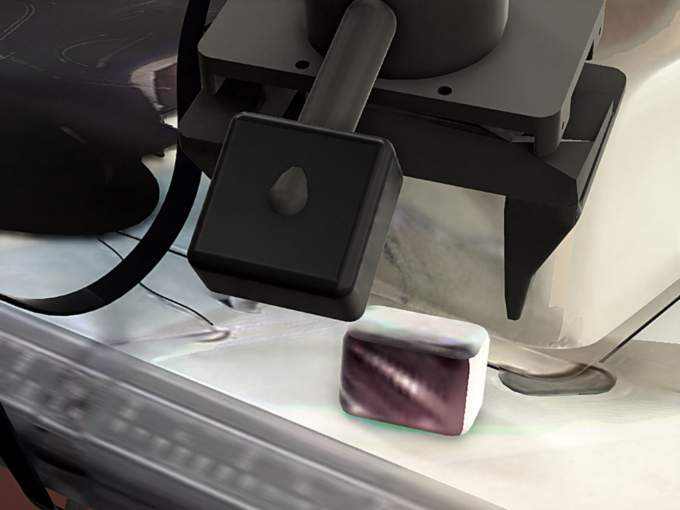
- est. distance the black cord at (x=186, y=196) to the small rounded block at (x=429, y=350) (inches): 5.0
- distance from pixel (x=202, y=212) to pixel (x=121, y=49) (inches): 21.4
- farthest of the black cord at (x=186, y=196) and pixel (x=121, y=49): pixel (x=121, y=49)
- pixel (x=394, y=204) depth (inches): 15.9
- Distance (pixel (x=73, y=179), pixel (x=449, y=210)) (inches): 7.7
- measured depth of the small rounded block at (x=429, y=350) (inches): 21.7
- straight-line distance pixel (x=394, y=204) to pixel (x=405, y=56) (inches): 2.0
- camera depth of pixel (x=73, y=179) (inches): 29.3
